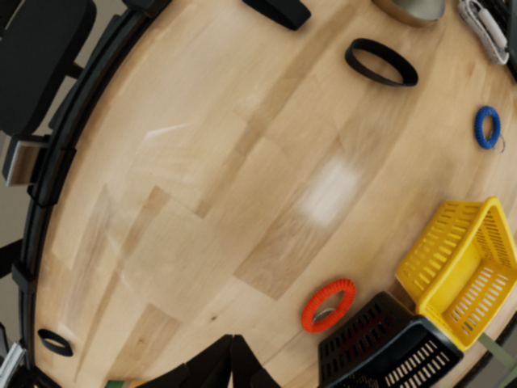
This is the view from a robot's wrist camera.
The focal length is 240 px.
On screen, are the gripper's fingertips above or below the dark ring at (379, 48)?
below
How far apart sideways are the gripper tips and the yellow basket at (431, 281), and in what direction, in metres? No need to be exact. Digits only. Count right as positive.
0.14
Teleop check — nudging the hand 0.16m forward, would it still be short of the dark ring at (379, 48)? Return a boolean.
false
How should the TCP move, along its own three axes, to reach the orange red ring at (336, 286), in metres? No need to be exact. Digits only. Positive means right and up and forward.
[0.08, -0.02, 0.08]
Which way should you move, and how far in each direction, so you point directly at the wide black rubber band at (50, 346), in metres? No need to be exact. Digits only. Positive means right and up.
[-0.26, -0.14]
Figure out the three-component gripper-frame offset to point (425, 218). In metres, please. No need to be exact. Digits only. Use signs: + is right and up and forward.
[0.17, 0.03, 0.09]
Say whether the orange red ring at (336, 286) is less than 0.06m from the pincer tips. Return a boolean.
false
